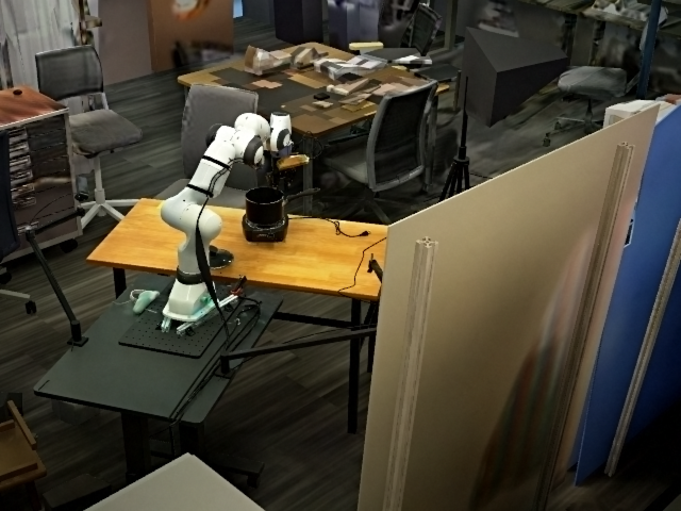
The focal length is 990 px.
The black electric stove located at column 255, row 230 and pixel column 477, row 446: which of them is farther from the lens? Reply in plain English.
The black electric stove located at column 255, row 230, I'd say.

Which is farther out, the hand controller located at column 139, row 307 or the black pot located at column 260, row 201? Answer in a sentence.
I think the black pot.

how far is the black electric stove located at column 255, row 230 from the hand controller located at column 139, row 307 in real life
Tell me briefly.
Roughly 0.69 metres.

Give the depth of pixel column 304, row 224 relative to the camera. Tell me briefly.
Depth: 4.33 metres.

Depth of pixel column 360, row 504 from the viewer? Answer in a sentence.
Pixel column 360, row 504 sits about 2.71 metres away.

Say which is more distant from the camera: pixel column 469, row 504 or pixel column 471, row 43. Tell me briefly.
pixel column 471, row 43

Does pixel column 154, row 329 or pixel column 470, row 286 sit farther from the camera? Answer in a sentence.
Pixel column 154, row 329 is more distant.

